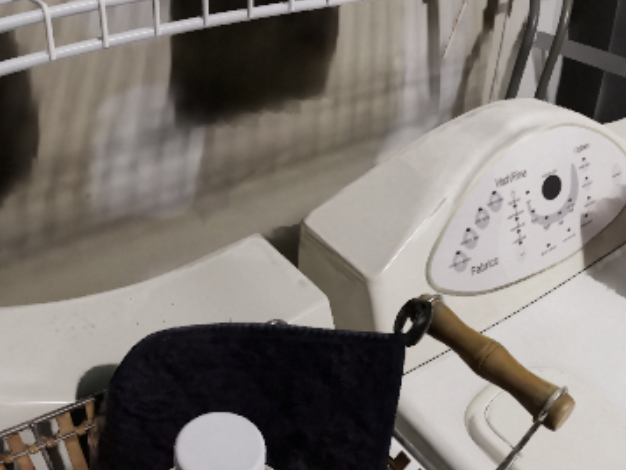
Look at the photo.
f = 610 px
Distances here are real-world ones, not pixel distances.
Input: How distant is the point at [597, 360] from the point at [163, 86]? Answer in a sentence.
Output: I'd say 51.5 centimetres.
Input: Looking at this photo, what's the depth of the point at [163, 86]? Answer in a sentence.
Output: Its depth is about 63.7 centimetres.
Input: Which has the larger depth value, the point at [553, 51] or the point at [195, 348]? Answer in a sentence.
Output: The point at [553, 51] is farther.
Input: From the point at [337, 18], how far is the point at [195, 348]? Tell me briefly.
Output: Roughly 55.4 centimetres in a straight line.
